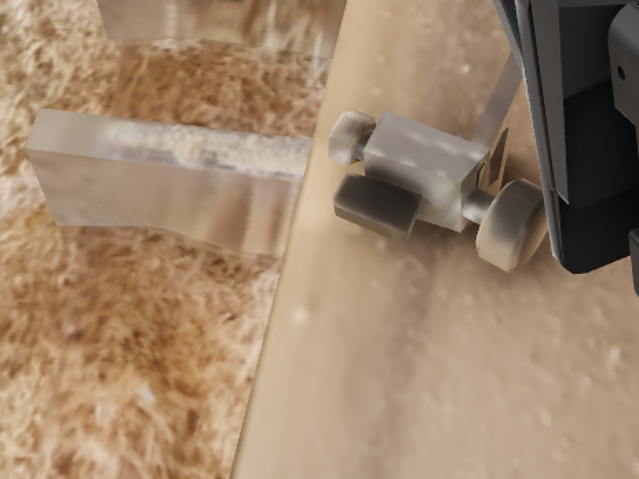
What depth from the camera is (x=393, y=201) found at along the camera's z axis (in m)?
0.36

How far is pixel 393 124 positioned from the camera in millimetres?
364

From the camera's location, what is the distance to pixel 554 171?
272 millimetres

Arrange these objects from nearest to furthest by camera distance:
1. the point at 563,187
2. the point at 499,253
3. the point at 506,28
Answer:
the point at 563,187, the point at 506,28, the point at 499,253

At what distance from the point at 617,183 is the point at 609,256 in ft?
0.07

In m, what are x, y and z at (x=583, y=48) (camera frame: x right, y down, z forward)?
(0.044, -0.032, 0.248)

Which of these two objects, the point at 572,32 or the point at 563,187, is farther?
the point at 563,187

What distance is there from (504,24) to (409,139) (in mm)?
49

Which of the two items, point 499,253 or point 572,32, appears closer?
point 572,32

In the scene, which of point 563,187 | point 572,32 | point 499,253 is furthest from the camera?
point 499,253

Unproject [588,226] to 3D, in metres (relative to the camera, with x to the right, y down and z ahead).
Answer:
(0.051, -0.002, 0.285)

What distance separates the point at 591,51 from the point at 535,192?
10.8 cm

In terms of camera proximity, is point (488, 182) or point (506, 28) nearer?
point (506, 28)

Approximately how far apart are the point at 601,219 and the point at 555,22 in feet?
0.17

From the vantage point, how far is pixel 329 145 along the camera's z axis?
37.4cm

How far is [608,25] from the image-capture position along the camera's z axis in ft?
0.80

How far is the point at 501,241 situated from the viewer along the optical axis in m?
0.35

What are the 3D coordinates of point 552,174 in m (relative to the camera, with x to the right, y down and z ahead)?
(0.042, -0.012, 0.273)

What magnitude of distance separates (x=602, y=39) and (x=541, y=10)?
1.1 cm

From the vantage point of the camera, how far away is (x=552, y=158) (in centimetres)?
27.0

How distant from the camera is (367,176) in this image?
14.41 inches

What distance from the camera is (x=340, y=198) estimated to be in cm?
36.3

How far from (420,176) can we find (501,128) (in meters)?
0.03
